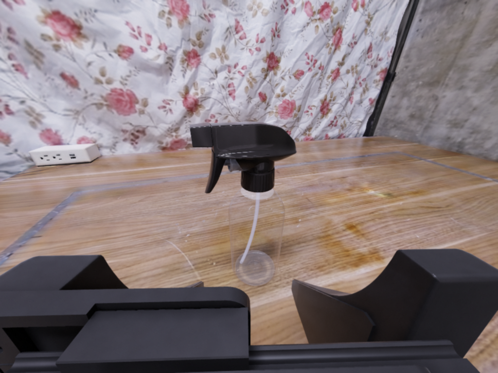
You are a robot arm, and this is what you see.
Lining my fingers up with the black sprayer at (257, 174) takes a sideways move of 0.9 centimeters right.
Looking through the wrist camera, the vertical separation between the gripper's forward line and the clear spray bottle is 3.5 centimeters up.
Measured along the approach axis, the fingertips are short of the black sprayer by 3.5 centimeters.
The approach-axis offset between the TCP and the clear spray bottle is 2.8 centimeters.
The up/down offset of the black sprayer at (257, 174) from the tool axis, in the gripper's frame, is 8.5 centimeters up.
